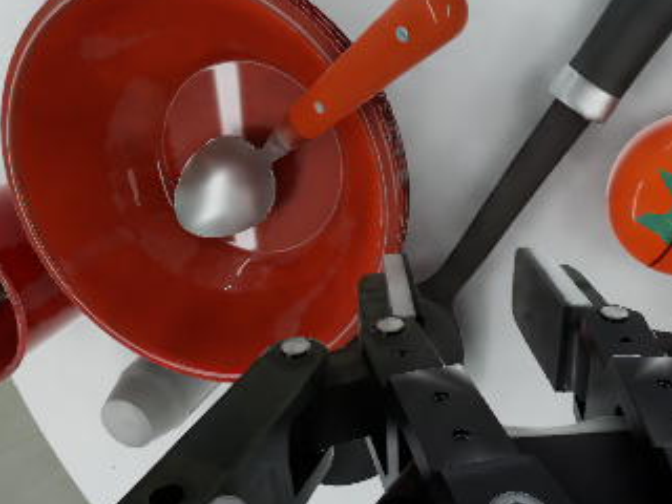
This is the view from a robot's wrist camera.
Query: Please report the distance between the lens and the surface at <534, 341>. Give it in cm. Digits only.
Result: 15.0
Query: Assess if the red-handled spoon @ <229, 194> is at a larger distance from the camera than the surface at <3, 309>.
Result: nope
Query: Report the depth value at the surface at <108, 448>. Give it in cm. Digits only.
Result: 42.4
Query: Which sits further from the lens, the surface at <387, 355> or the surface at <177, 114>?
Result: surface at <177, 114>
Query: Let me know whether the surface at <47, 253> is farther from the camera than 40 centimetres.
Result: nope
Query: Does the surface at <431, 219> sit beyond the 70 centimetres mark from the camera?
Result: nope
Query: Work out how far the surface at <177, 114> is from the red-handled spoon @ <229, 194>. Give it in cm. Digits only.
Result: 4.2
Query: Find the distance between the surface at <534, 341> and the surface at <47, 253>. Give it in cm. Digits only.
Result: 21.0
